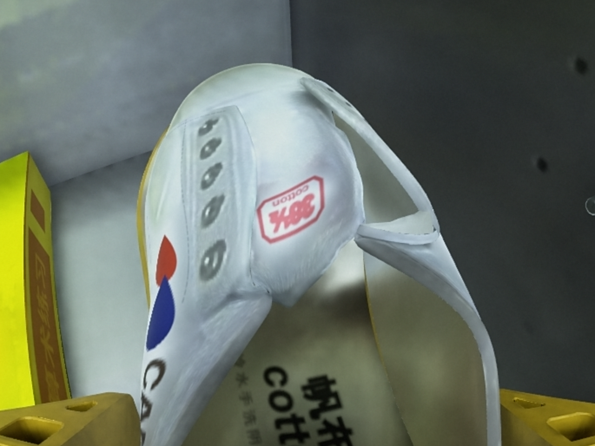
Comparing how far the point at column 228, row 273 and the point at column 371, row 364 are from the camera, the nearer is the point at column 228, row 273.
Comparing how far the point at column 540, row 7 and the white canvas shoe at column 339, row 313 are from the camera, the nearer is the point at column 540, row 7.
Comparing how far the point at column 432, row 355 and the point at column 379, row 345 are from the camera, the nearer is the point at column 432, row 355.
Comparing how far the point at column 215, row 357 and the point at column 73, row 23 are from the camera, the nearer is the point at column 215, row 357.
